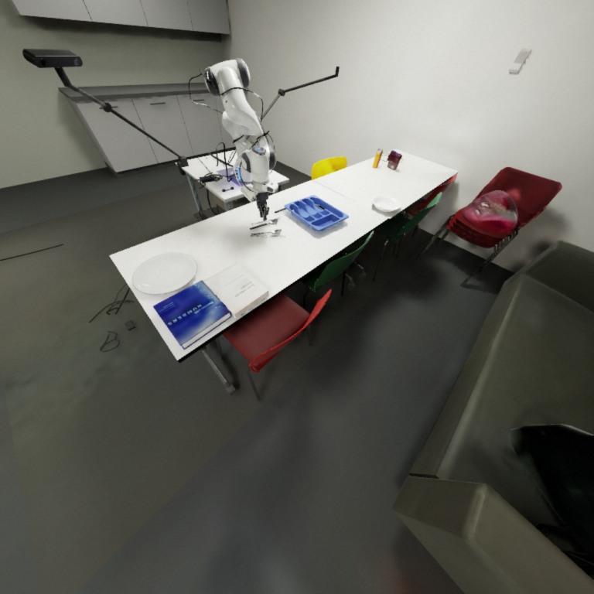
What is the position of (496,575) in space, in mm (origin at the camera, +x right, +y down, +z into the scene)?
(533, 747, 544)

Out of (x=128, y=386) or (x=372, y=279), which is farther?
(x=372, y=279)

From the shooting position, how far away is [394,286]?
2.04 metres

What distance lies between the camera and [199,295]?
2.821ft

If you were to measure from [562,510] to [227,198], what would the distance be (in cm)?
219.7

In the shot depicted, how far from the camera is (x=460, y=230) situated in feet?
6.29

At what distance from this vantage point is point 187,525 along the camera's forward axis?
0.98 meters

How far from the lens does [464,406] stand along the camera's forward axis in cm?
102.7

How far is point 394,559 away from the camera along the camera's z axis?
3.123 feet

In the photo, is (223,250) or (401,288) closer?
(223,250)

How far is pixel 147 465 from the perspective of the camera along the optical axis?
1.10 meters

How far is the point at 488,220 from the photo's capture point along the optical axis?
1.71 metres

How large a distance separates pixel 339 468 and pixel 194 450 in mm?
822

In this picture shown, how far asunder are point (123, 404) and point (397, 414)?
174.7cm

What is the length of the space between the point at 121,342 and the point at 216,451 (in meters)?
1.06

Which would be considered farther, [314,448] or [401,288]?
[401,288]

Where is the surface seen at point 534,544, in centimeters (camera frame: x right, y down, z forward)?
(64.6, 67.4, 55.2)
